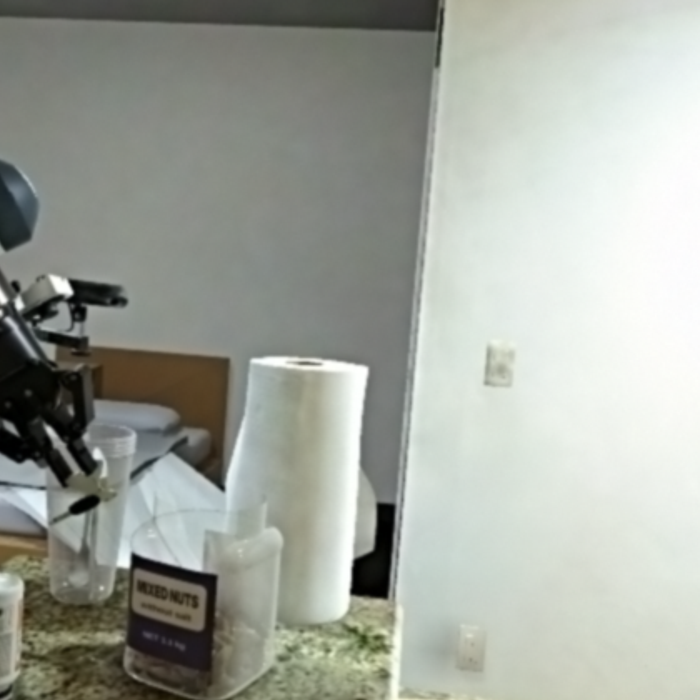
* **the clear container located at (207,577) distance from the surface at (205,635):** 5.2 centimeters
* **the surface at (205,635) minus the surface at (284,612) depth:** -19.9 centimeters
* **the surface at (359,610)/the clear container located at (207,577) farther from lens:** the surface at (359,610)
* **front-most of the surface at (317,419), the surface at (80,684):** the surface at (80,684)
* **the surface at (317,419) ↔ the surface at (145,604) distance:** 27.0 centimeters
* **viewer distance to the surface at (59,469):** 86.4 centimeters
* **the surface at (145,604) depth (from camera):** 79.3 centimeters
